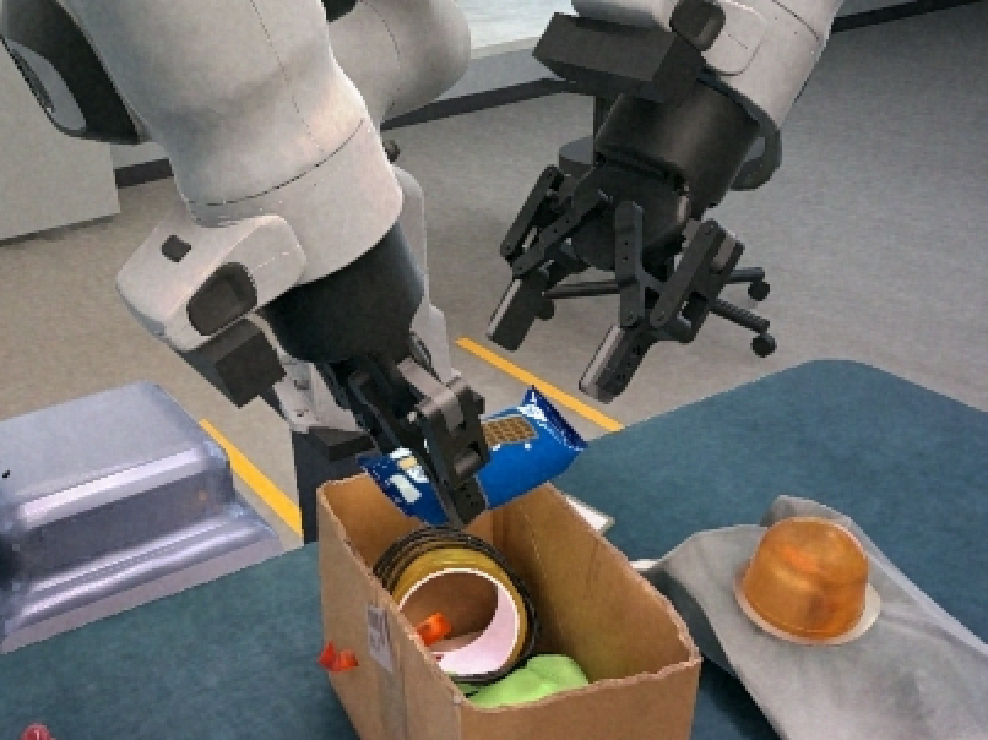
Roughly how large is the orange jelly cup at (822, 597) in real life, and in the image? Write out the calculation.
Actual size ~ 8.6 cm
Edge pixels: (762, 538), (860, 635)
Size in the image = sqrt((860 - 762)**2 + (635 - 538)**2) = 138 px
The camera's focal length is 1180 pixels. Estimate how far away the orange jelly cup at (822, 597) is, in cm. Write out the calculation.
Depth = focal length * actual size / size in the image = 1180 * 8.6 / 138 = 73.5 cm
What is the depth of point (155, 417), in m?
1.132
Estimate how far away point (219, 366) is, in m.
0.479
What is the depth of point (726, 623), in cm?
76.4
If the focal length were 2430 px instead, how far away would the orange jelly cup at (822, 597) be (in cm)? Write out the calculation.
Depth = focal length * actual size / size in the image = 2430 * 8.6 / 138 = 151.4 cm
